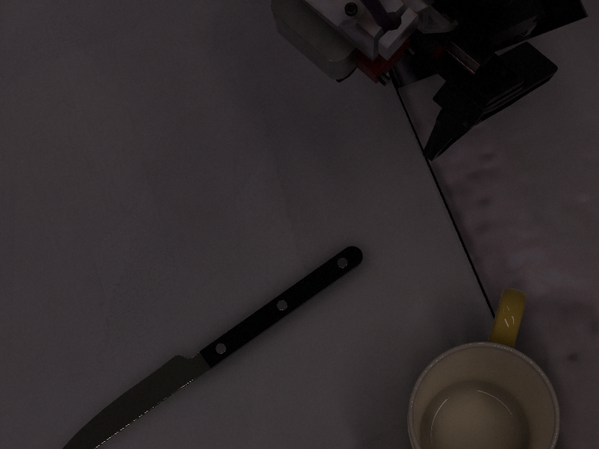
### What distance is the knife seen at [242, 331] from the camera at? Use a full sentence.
The knife seen at [242, 331] appears at a camera distance of 92.2 cm.

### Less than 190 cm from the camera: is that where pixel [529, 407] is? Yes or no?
Yes

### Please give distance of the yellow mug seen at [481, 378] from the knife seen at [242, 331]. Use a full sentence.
A string stretched from the yellow mug seen at [481, 378] to the knife seen at [242, 331] would measure 14.8 cm.

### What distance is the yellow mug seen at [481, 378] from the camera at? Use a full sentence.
The distance between the lens and the yellow mug seen at [481, 378] is 89.4 cm.

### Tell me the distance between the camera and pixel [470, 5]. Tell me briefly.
The depth at pixel [470, 5] is 68.6 cm.

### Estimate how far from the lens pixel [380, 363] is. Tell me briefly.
The camera is separated from pixel [380, 363] by 91.9 cm.

